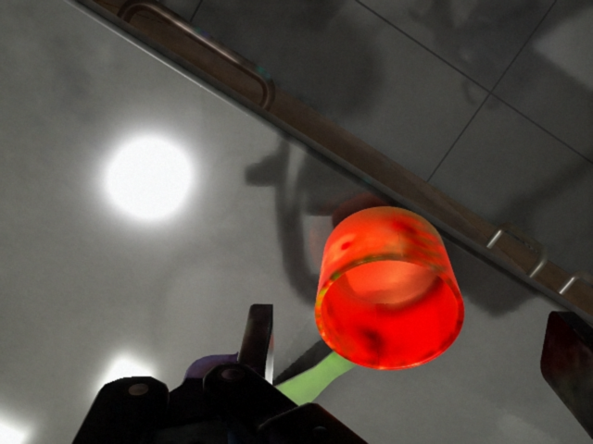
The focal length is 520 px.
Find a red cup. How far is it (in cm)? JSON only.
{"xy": [371, 276], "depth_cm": 23.9}
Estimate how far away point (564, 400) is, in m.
0.14
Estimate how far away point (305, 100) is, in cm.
111.6
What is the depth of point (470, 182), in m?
1.17
